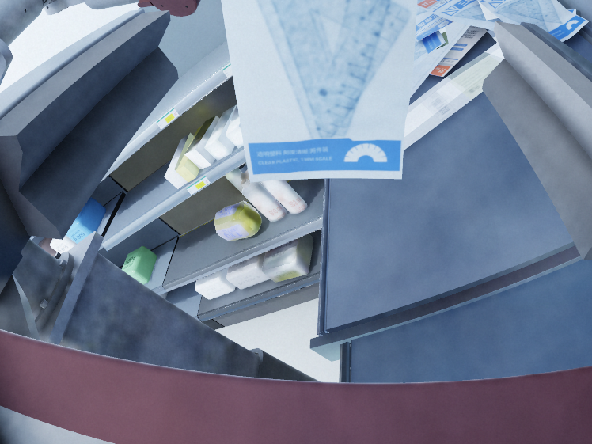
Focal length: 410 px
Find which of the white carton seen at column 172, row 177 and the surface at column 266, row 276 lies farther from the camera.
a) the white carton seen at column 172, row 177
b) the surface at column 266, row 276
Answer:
b)
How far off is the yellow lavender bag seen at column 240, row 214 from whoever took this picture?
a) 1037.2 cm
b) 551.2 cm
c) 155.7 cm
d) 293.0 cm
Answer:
c)
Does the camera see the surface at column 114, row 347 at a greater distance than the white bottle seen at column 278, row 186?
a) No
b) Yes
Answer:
a)
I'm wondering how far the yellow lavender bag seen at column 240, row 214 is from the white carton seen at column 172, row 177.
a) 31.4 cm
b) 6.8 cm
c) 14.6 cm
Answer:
a)
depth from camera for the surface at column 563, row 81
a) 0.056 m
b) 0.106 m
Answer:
a)
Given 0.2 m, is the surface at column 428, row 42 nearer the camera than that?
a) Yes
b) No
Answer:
b)
